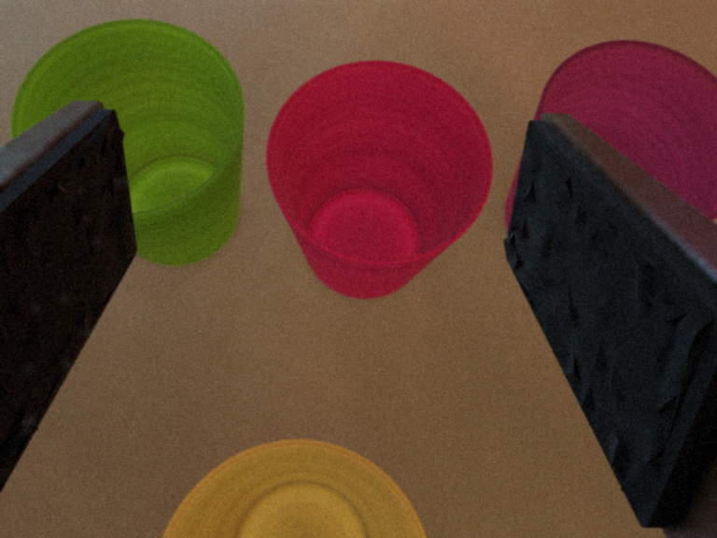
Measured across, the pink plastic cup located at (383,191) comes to 7.6 centimeters.
